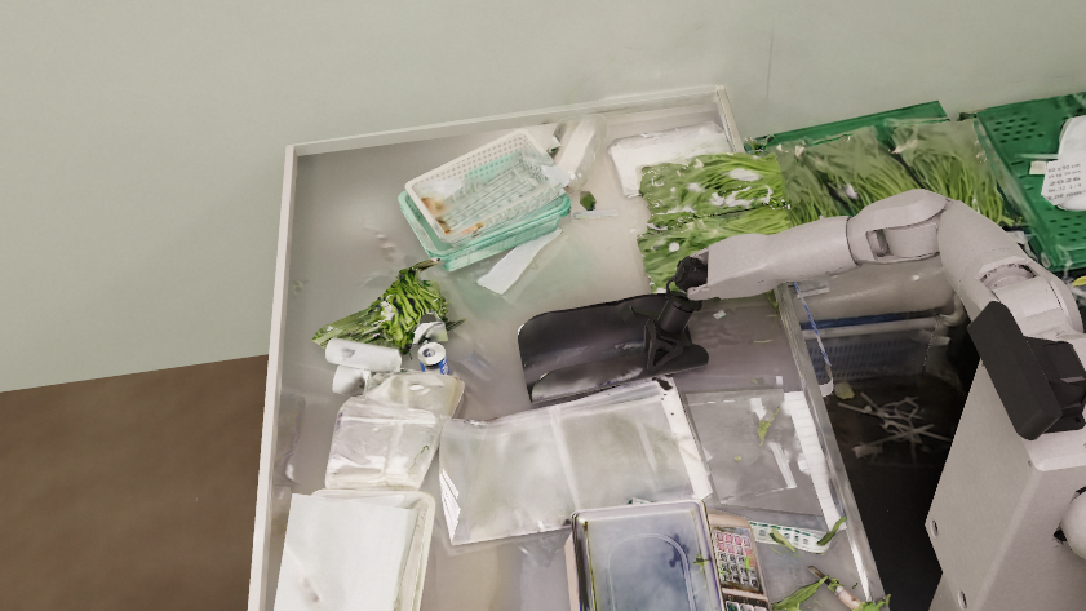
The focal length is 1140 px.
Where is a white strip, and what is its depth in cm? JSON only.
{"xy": [818, 477], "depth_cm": 220.5}
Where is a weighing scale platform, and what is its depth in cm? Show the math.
Pixel: (670, 609)
Edge pixels: (578, 599), (721, 584)
Size in pixels = sqrt((721 - 578)^2 + (599 - 584)^2) = 144 px
Actual size ≈ 24.8 cm
Depth = focal length * actual size / size in pixels = 1140 * 24.8 / 144 = 196.3 cm
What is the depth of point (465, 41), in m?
2.776
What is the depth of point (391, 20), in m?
2.709
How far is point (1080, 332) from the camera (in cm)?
150.7
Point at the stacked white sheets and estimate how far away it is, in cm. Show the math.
Pixel: (354, 550)
Edge pixels: (280, 568), (408, 589)
Size in pixels = sqrt((408 - 280)^2 + (589 - 568)^2) = 130 px
Actual size ≈ 23.7 cm
Depth = focal length * actual size / size in pixels = 1140 * 23.7 / 130 = 207.8 cm
